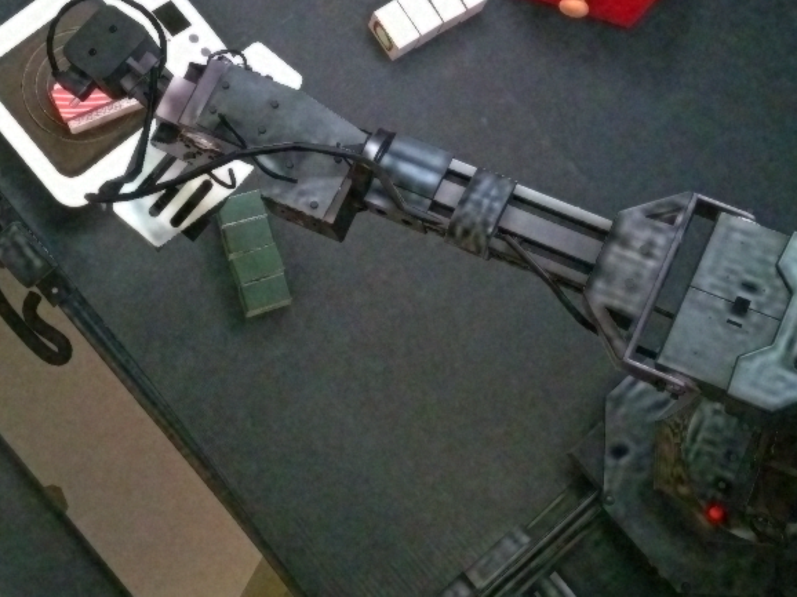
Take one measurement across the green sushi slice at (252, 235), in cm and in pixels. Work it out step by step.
Real size ~ 3.9 cm
Edge pixels: (223, 244), (272, 230)
Size in the image = sqrt((272 - 223)**2 + (244 - 230)**2) = 51 px
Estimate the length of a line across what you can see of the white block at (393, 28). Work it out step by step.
Real size ~ 4.3 cm
Edge pixels: (379, 8), (408, 51)
Size in the image = sqrt((408 - 379)**2 + (51 - 8)**2) = 52 px
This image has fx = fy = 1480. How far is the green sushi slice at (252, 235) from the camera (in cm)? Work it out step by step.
Distance = focal length * real size / size in the image = 1480 * 3.9 / 51 = 113.2 cm
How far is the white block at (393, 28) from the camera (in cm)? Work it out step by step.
Distance = focal length * real size / size in the image = 1480 * 4.3 / 52 = 122.4 cm
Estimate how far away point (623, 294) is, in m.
0.773
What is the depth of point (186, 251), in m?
1.171
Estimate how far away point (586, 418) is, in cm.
117.8
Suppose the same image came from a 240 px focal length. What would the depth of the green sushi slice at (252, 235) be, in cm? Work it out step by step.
Distance = focal length * real size / size in the image = 240 * 3.9 / 51 = 18.4 cm
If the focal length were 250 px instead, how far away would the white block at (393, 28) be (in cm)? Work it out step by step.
Distance = focal length * real size / size in the image = 250 * 4.3 / 52 = 20.7 cm
